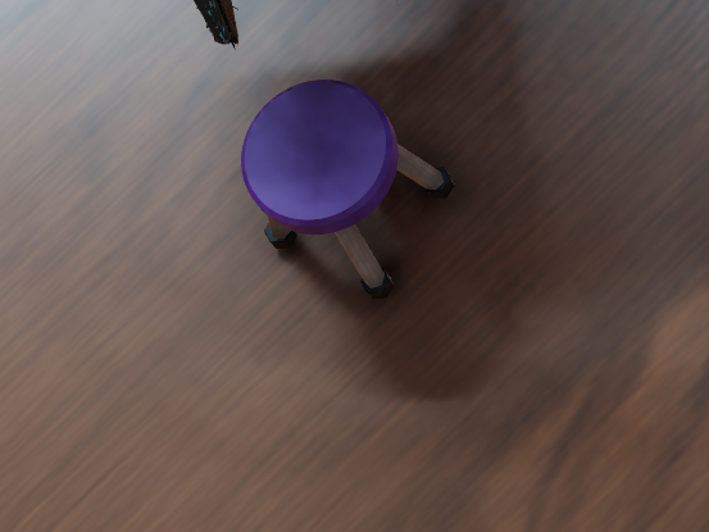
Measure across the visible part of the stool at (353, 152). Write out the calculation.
Actual span ≈ 4.3 cm
Edges: (305, 233), (380, 108)
Apparent span = √((380 - 305)² + (233 - 108)²) = 146 px
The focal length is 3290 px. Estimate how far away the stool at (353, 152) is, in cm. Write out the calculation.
Depth = focal length · actual span / apparent span = 3290 · 4.3 / 146 = 96.9 cm
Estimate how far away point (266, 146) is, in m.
0.967
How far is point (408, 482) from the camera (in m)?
0.969
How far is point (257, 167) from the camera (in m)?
0.965
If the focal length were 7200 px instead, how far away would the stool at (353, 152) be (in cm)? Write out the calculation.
Depth = focal length · actual span / apparent span = 7200 · 4.3 / 146 = 212.1 cm
